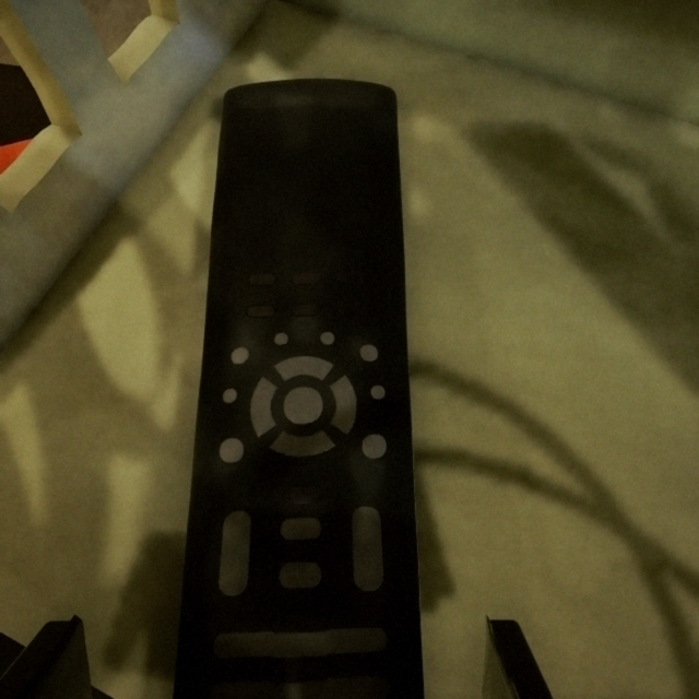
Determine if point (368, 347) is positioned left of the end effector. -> No
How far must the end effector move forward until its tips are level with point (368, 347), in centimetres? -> Point (368, 347): 2.5 centimetres.
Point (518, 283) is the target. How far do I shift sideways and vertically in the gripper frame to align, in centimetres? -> It's 7.1 centimetres right and 7.6 centimetres up in the gripper's frame.
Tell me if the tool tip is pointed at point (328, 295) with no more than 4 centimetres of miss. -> No
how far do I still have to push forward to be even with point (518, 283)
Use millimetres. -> Point (518, 283): 67 millimetres.
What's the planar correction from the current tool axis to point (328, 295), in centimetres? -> It's 0.8 centimetres right and 7.4 centimetres up.
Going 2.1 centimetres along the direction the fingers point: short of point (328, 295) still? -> Yes
